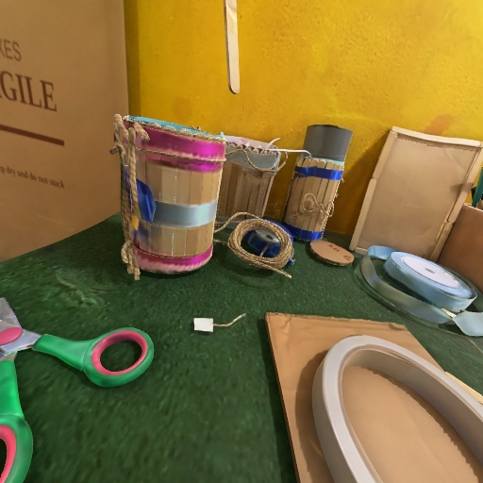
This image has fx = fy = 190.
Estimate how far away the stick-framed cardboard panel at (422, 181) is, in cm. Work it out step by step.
True size ≈ 17.1 cm
Endpoints: (401, 250), (437, 136)
Apparent size = √((437 - 401)² + (250 - 136)²) = 120 px
Distance = focal length × true size / apparent size = 190 × 17.1 / 120 = 27.1 cm
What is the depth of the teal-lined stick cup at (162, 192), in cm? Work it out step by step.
True size ≈ 12.1 cm
Endpoints: (152, 272), (172, 122)
Apparent size = √((172 - 152)² + (272 - 122)²) = 151 px
Distance = focal length × true size / apparent size = 190 × 12.1 / 151 = 15.2 cm
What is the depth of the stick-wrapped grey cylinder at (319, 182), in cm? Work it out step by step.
True size ≈ 6.6 cm
Endpoints: (292, 175), (337, 188)
Apparent size = √((337 - 292)² + (188 - 175)²) = 47 px
Distance = focal length × true size / apparent size = 190 × 6.6 / 47 = 26.7 cm
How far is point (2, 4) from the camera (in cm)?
26.6
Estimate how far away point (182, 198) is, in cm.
14.7
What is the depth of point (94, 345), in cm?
11.2
